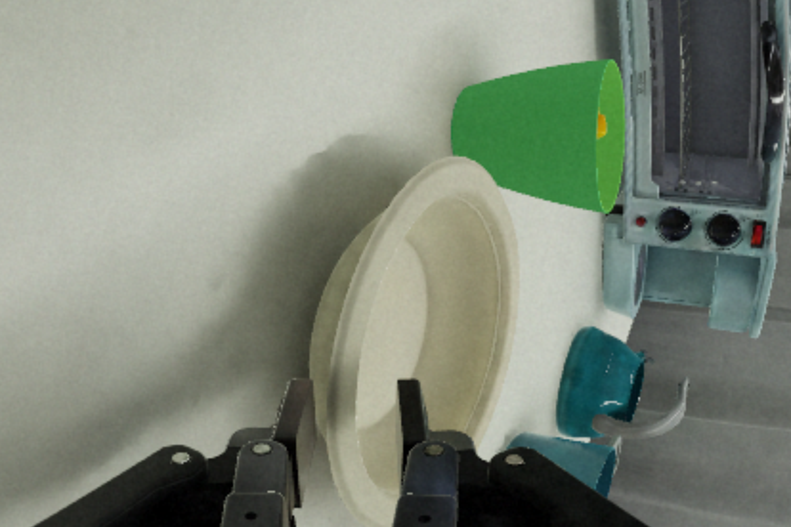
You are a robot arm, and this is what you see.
**Question:** Are my finger tips less than 20 cm off from the green cup located at (528, 119)? Reply YES or NO.
**Answer:** YES

**Question:** Tell me whether pixel (490, 317) or the teal kettle located at (598, 377) is closer to the end effector's fingertips. Tell me briefly.
**Answer:** The nearer one: pixel (490, 317).

**Question:** How should the jaws travel relative to themselves to get to pixel (448, 60)? Round it. Reply in plain English.
**Answer:** 4 cm right, 11 cm up and 14 cm forward from the fingertips.

